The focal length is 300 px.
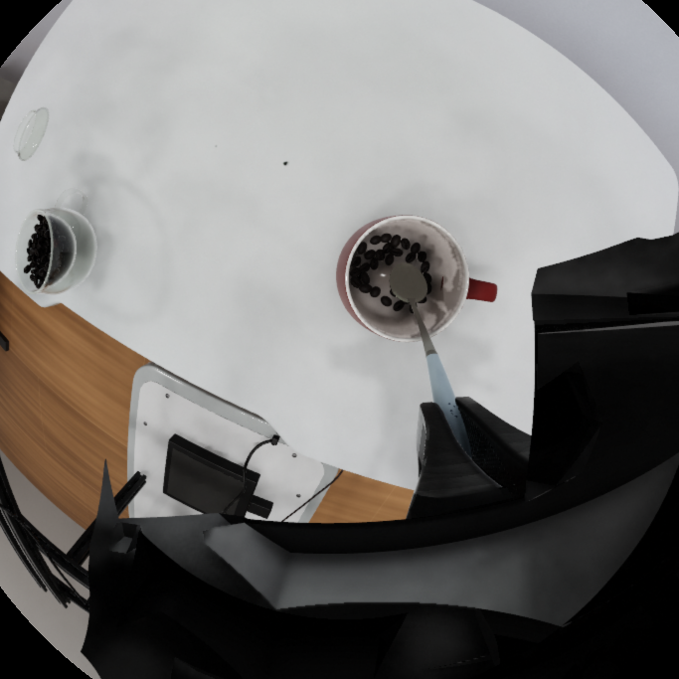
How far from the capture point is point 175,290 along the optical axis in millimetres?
269

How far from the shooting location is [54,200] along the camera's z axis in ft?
0.792

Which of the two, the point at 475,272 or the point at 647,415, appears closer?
the point at 647,415

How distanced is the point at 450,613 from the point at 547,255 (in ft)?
1.090

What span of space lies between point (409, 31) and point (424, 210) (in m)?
0.220

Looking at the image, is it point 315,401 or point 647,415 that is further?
point 315,401

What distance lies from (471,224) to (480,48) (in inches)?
8.85

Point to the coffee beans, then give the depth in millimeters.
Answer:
(368, 254), 244 millimeters

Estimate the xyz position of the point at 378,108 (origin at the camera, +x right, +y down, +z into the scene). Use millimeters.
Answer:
(34, -216, 223)

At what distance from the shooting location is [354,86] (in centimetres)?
21.7

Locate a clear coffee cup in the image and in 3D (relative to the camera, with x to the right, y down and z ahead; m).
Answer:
(82,250), at (-0.268, -0.088, 0.222)

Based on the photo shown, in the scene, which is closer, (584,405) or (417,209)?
(584,405)

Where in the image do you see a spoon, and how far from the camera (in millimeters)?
(410, 286), 205 millimeters

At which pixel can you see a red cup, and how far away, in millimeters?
(440,250), 220 millimeters

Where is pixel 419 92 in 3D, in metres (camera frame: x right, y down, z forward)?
(0.075, -0.239, 0.216)

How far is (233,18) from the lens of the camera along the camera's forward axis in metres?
0.189

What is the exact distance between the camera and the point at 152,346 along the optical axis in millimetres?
283

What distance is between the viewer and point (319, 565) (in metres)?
0.015

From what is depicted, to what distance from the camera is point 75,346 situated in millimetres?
1090

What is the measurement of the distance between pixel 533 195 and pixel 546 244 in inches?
2.06

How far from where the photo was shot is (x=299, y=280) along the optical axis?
0.868 feet
